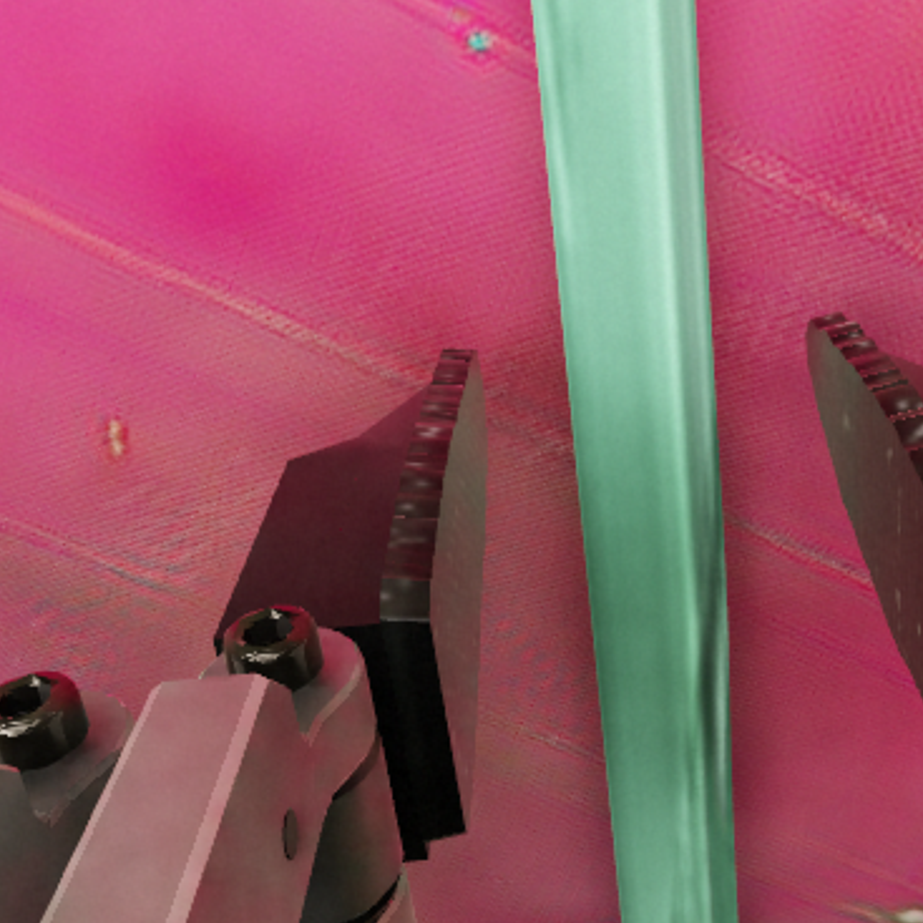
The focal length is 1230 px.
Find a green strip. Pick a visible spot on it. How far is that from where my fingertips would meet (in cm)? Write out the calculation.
Where the fingertips would meet: at (642, 375), depth ≈ 13.8 cm
Green strip: at (630, 33), depth ≈ 12.7 cm
Ahead = object depth − fingertip depth = 12.7 − 13.8 = -1.1 cm
Right of the fingertips ≈ -0.2 cm
Down from the fingertips ≈ -3.5 cm
Distance = √(ahead² + right² + down²) = √((-1.1)² + (-0.2)² + (-3.5)²) = 3.7 cm
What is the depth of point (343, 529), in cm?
9.0
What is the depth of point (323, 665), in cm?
7.2
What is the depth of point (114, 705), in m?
0.071
